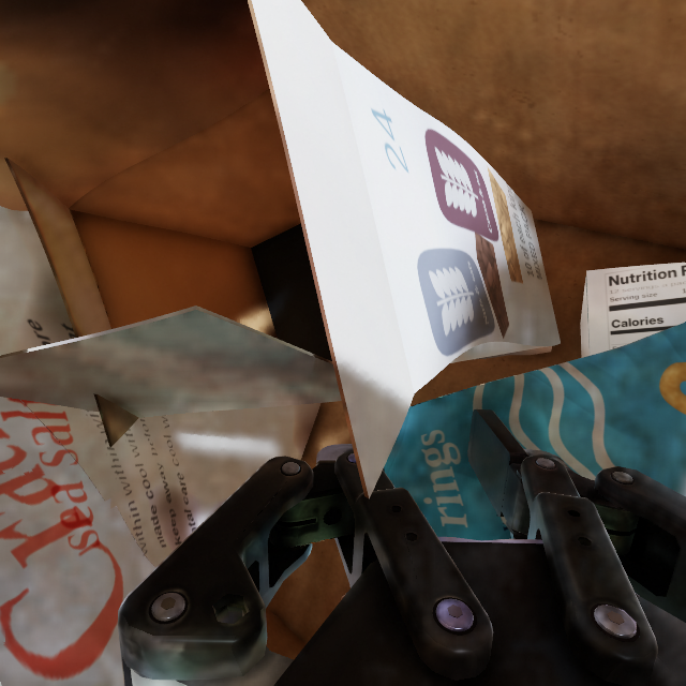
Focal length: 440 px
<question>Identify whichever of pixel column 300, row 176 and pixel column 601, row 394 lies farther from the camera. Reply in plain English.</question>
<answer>Of pixel column 300, row 176 and pixel column 601, row 394, the one with the larger depth is pixel column 601, row 394.</answer>
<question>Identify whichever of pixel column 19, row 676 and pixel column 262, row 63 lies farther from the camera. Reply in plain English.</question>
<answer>Of pixel column 19, row 676 and pixel column 262, row 63, the one with the larger depth is pixel column 19, row 676.</answer>
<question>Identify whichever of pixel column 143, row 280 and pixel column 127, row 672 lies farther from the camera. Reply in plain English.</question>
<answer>Of pixel column 143, row 280 and pixel column 127, row 672, the one with the larger depth is pixel column 143, row 280.</answer>
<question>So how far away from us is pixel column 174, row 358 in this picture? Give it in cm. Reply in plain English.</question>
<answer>The camera sees pixel column 174, row 358 at a depth of 8.4 centimetres.</answer>
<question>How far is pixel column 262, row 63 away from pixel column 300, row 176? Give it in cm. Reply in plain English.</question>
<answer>Taking depth into account, pixel column 262, row 63 and pixel column 300, row 176 are 6.0 centimetres apart.</answer>
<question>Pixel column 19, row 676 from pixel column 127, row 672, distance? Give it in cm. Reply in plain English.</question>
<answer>The distance of pixel column 19, row 676 from pixel column 127, row 672 is about 12.6 centimetres.</answer>
